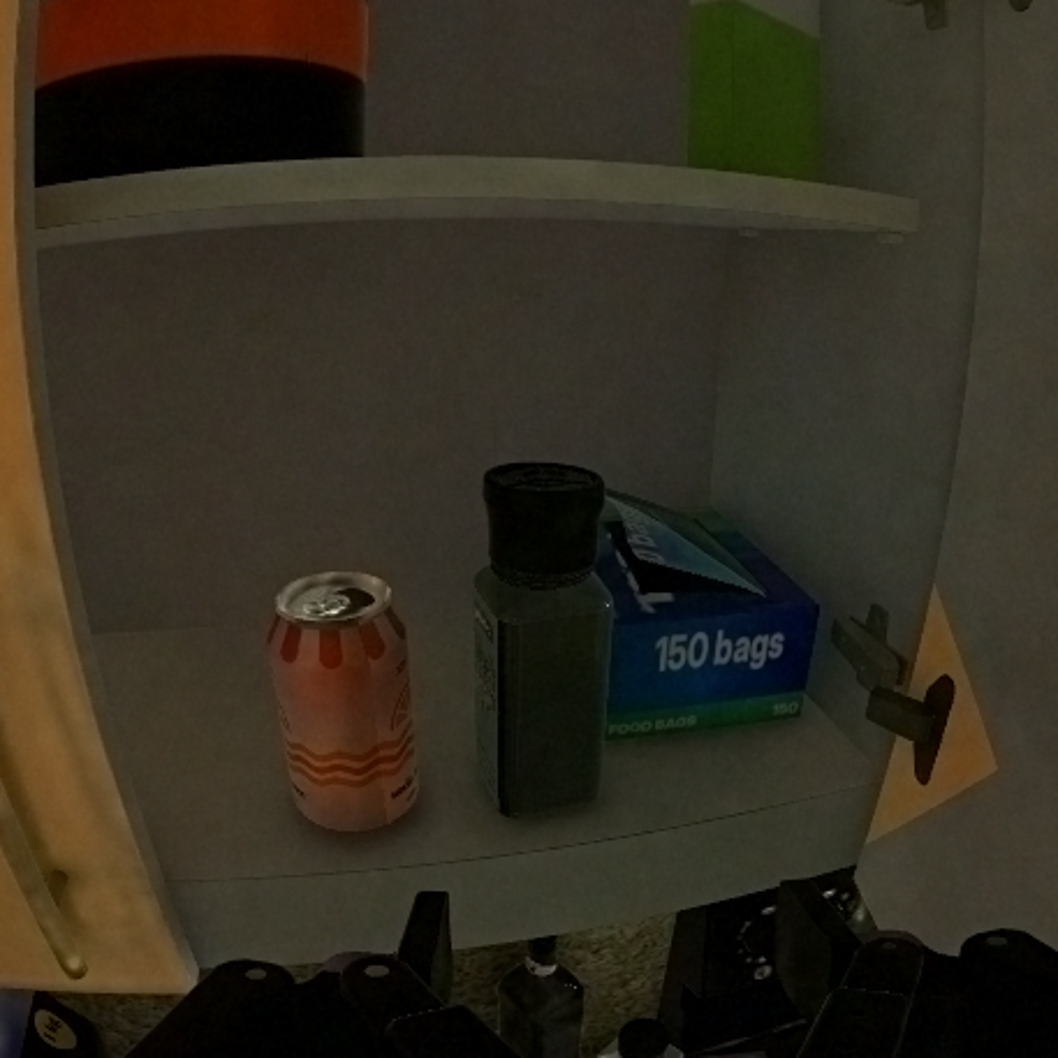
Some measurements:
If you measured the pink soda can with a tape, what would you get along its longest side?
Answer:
5.0 inches
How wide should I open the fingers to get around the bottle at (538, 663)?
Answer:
2.6 inches
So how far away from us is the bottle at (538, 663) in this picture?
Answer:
14.0 inches
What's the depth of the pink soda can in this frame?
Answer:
12.9 inches
